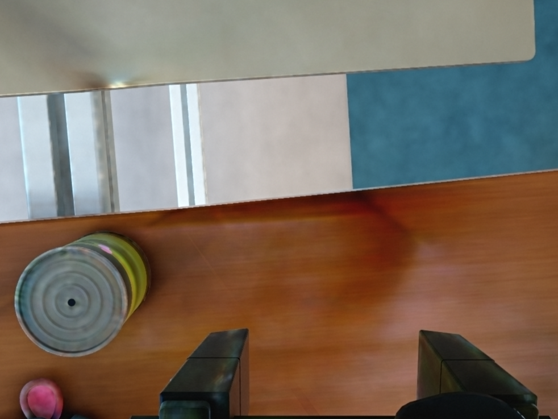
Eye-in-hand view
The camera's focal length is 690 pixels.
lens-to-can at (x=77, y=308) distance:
26.5 cm
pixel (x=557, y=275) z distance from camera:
32.8 cm
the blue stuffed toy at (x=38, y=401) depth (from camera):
31.5 cm
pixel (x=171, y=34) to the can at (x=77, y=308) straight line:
11.0 cm
